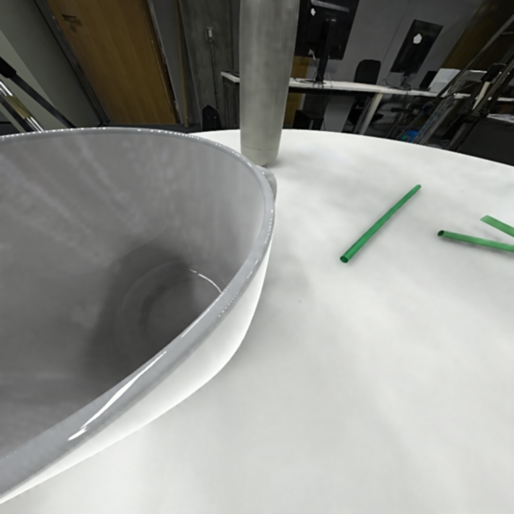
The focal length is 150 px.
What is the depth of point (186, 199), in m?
0.081
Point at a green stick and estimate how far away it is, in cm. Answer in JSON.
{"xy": [367, 237], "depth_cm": 16.5}
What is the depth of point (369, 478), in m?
0.072
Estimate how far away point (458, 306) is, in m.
0.130
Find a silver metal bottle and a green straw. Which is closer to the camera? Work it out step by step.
Silver metal bottle: pixel (265, 122), depth ≈ 22.4 cm
Green straw: pixel (484, 242), depth ≈ 17.3 cm
Compare the depths: 17.3 < 22.4
Closer to the camera: green straw
